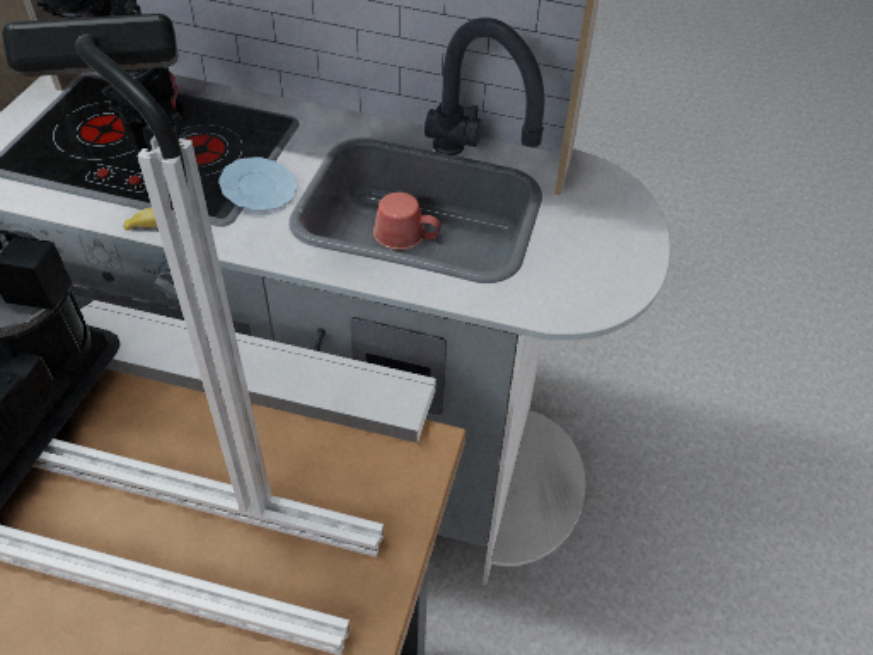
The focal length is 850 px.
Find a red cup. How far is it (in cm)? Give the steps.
Location: (410, 229)
Edge pixels: (375, 220), (437, 220)
Size in the image = 437 − 375 = 62 px
Physical size ≈ 6.8 cm
Distance from the camera = focal length × physical size ÷ size in the image = 850 × 6.8 ÷ 62 = 93.2 cm
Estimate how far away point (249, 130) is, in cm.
97.2
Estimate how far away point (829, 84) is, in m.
2.182
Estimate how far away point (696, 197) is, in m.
1.833
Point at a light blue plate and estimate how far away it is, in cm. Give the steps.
Location: (254, 176)
Edge pixels: (219, 183), (296, 183)
Size in the image = 296 − 219 = 77 px
Physical size ≈ 7.8 cm
Distance from the camera = focal length × physical size ÷ size in the image = 850 × 7.8 ÷ 77 = 86.1 cm
